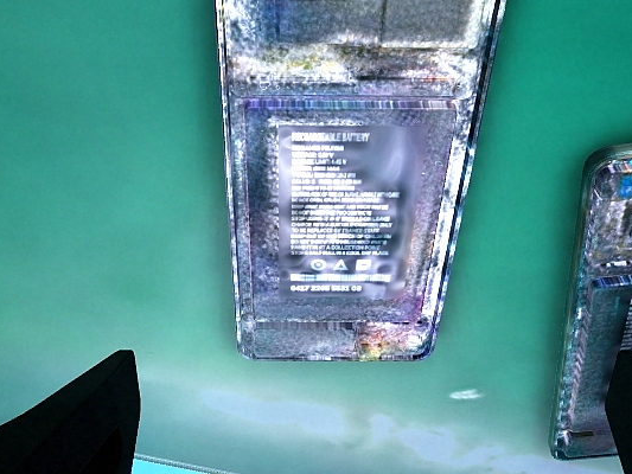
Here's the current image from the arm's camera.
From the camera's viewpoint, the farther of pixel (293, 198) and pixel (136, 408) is pixel (293, 198).
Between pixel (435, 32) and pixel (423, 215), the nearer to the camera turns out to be pixel (435, 32).
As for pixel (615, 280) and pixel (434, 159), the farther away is pixel (615, 280).
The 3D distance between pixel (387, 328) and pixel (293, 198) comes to 3 in.
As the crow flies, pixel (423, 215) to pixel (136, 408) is 5 in.
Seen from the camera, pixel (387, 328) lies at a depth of 10 in.
